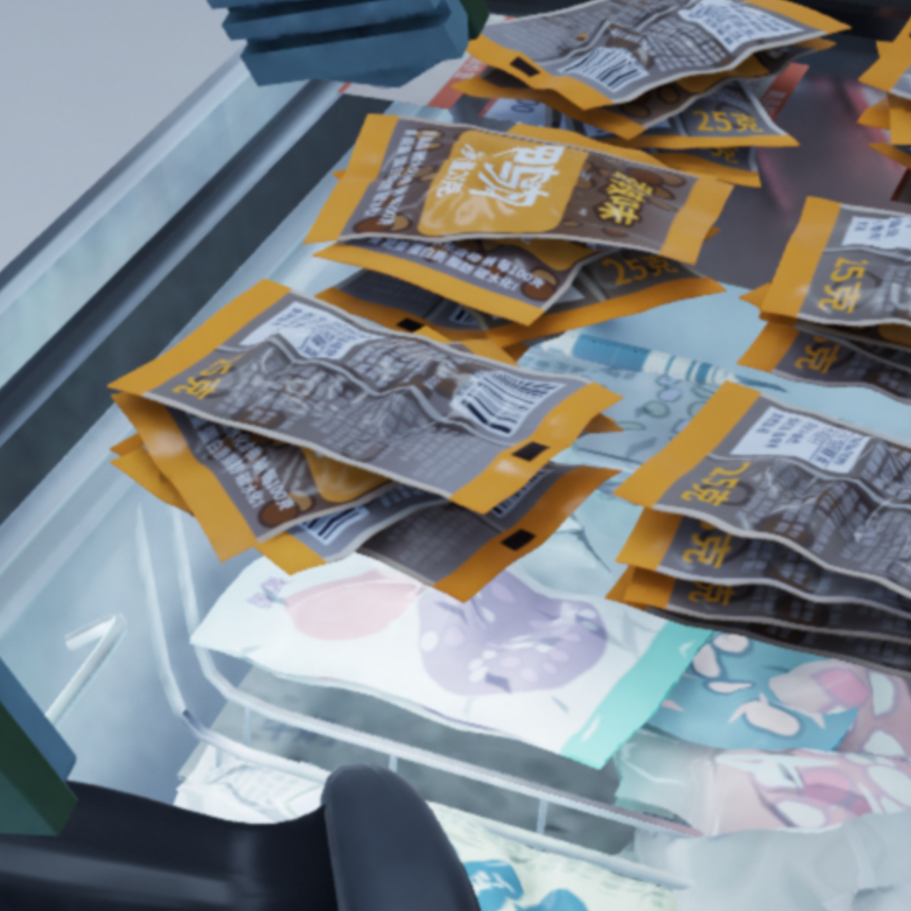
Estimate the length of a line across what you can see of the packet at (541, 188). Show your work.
Actual size ≈ 11.6 cm
Edge pixels: (341, 178), (726, 199)
Apparent size = √((726 - 341)² + (199 - 178)²) = 386 px
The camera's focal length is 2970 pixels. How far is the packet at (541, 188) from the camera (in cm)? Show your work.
Depth = focal length × actual size / apparent size = 2970 × 11.6 / 386 = 89.3 cm
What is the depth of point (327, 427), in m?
0.769
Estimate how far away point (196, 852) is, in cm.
60.1
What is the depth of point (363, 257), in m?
0.868
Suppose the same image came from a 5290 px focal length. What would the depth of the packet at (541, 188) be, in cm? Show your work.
Depth = focal length × actual size / apparent size = 5290 × 11.6 / 386 = 159.0 cm
